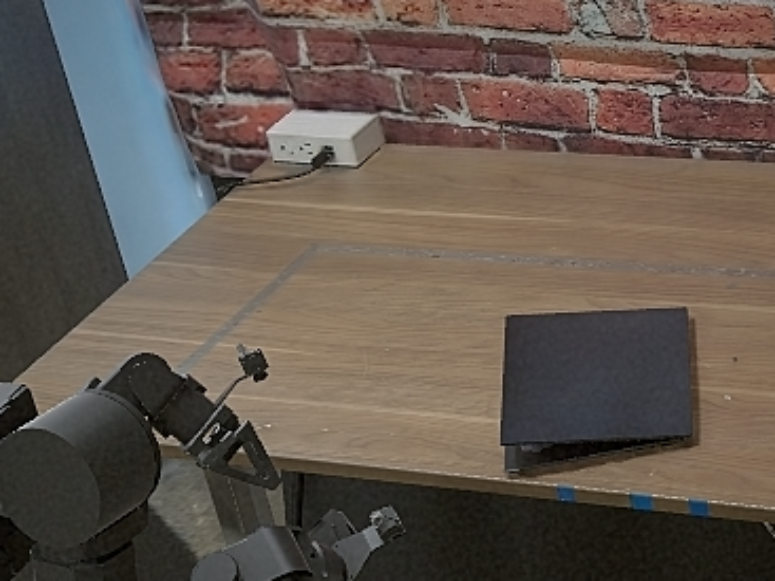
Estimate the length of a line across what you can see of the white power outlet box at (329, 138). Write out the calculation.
Physical span ≈ 16.0 cm
Opposite edges: (266, 135), (386, 142)
Span in pixels = sqrt((386 - 266)^2 + (142 - 135)^2) = 120 px
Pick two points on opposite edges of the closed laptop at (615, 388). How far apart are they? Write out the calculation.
Physical span ≈ 21.1 cm
Opposite edges: (502, 394), (690, 385)
Span in pixels = sqrt((690 - 502)^2 + (394 - 385)^2) = 188 px
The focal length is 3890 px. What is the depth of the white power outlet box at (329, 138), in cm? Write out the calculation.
Depth = focal length * physical span / span in pixels = 3890 * 16.0 / 120 = 518.7 cm
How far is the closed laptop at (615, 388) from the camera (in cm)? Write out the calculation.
Depth = focal length * physical span / span in pixels = 3890 * 21.1 / 188 = 436.6 cm
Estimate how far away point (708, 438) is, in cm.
430.0
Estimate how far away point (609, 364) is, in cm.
443.5
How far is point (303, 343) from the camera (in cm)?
470.9
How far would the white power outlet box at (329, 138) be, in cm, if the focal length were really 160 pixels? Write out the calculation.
Depth = focal length * physical span / span in pixels = 160 * 16.0 / 120 = 21.3 cm
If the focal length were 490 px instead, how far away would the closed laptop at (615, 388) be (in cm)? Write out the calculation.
Depth = focal length * physical span / span in pixels = 490 * 21.1 / 188 = 55.0 cm
